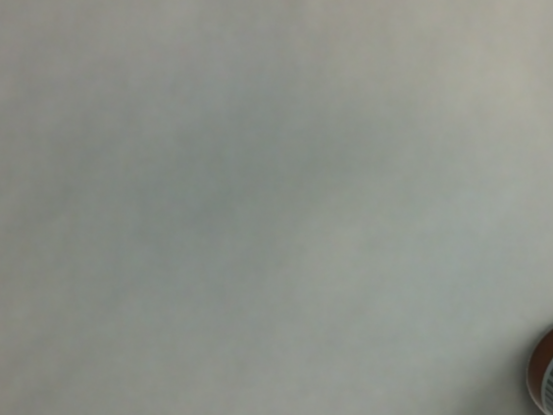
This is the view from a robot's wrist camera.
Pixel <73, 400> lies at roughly three hundred seven millimetres from the camera.
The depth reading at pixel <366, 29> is two hundred ninety-three millimetres.
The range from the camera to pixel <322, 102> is two hundred ninety-seven millimetres.
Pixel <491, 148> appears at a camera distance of three hundred twenty millimetres.
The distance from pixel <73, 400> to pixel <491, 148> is one hundred ninety-seven millimetres.
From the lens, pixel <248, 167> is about two hundred ninety-seven millimetres away.
